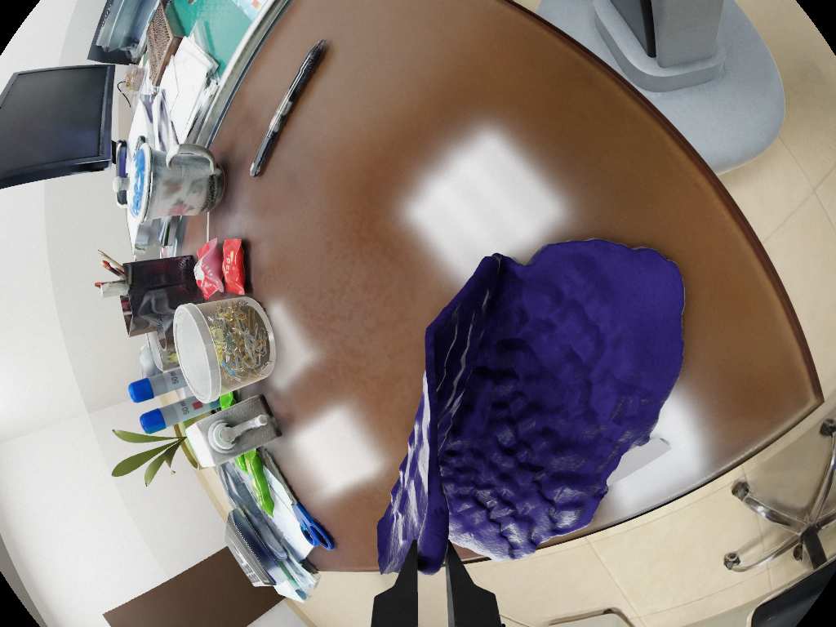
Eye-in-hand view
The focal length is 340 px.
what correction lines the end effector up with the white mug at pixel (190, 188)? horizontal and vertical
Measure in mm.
left by 244mm; up by 188mm
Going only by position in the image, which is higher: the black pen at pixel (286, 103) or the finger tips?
the black pen at pixel (286, 103)
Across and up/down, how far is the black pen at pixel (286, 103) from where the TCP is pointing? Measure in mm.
left by 120mm; up by 247mm
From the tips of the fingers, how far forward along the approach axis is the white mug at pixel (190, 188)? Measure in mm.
204mm
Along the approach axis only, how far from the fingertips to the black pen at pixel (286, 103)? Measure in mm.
171mm
